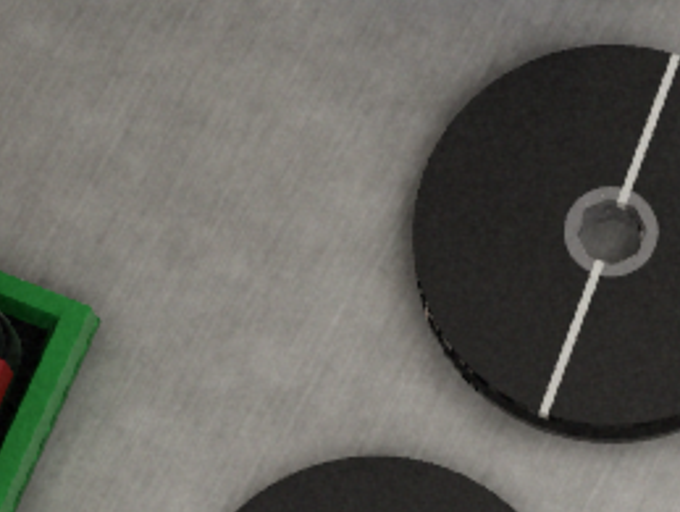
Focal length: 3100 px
Is the surface at (32, 171) less than 0.5m from the camera? (yes/no) -> no
Give an estimate of the distance between the surface at (229, 263) and the surface at (269, 463). (Unit: meters) -> 0.075m
Estimate how far from the lens the surface at (447, 363) is. (Unit: meters) -> 1.098m
For this image, is the surface at (53, 455) less than 3m away from the camera? (yes/no) -> yes
